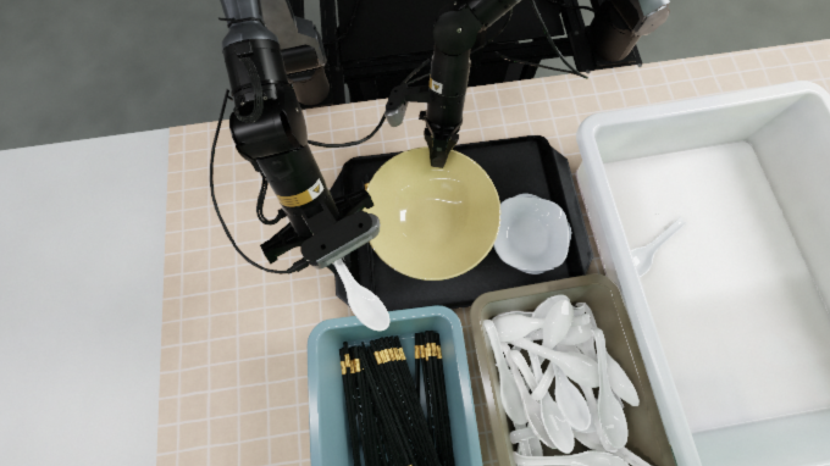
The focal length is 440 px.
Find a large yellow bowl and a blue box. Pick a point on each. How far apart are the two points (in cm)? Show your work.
Large yellow bowl: at (419, 228), depth: about 74.7 cm
Blue box: at (326, 337), depth: about 65.2 cm
Difference across the image: about 20.6 cm
Depth difference = 74.7 - 65.2 = 9.5 cm
Total distance = sqrt(difference across the image^2 + depth difference^2) = sqrt(20.6^2 + 9.5^2) = 22.7 cm
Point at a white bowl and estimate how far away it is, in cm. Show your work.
Location: (540, 223)
Edges: (531, 197), (531, 270)
Apparent span = 270 - 197 = 73 px
True span: about 12.4 cm
Depth = focal length * true span / apparent span = 440 * 12.4 / 73 = 74.7 cm
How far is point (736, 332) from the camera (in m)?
0.696
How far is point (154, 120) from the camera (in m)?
1.715
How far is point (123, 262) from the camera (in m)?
0.772
